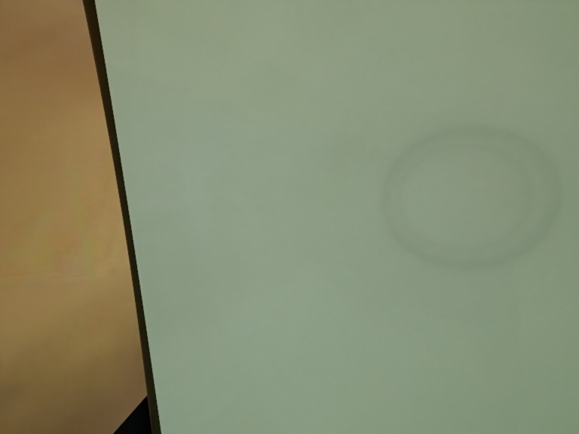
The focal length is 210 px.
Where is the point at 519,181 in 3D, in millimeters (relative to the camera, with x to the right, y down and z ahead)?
(65, -10, 58)

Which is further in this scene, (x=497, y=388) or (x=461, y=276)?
(x=461, y=276)

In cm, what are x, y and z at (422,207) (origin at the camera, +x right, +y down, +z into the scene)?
(5.1, -0.4, 7.8)

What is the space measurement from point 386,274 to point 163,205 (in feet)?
0.232

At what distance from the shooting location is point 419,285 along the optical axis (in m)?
0.066

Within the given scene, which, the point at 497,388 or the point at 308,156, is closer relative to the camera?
the point at 497,388

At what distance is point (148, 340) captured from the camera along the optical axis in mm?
42

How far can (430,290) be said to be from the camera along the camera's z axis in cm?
6.3

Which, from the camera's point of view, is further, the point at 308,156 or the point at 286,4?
the point at 308,156

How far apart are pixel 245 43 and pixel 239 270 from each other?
50 millimetres

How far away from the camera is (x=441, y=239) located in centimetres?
7.5

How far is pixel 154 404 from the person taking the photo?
3.7 cm

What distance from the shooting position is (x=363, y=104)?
0.181 feet

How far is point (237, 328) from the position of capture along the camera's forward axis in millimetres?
49

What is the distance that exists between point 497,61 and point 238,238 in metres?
0.065

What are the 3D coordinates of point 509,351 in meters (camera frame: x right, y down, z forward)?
(0.038, 0.023, 0.036)

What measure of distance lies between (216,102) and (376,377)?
0.213 ft

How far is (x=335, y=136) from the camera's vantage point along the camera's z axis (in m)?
0.063

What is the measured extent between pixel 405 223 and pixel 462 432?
0.066 metres

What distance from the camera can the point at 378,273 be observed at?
71 millimetres
